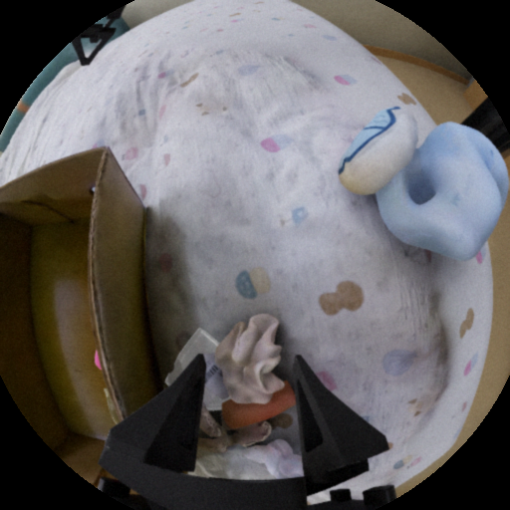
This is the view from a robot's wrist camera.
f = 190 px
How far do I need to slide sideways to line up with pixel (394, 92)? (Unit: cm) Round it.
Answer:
Right 15 centimetres
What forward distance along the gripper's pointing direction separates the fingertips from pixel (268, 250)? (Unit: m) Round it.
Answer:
0.05 metres
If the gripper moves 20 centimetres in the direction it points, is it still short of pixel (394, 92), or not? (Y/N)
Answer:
N
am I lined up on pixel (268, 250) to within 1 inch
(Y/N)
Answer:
N
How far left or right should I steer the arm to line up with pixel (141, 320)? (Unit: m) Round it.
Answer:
Left 0.08 metres
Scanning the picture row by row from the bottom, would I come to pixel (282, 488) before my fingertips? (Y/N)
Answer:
Y
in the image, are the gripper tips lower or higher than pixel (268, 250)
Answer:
Lower
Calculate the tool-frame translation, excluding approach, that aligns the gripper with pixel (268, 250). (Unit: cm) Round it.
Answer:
Right 1 centimetre / up 5 centimetres
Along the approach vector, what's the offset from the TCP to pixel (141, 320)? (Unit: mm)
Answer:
22 millimetres
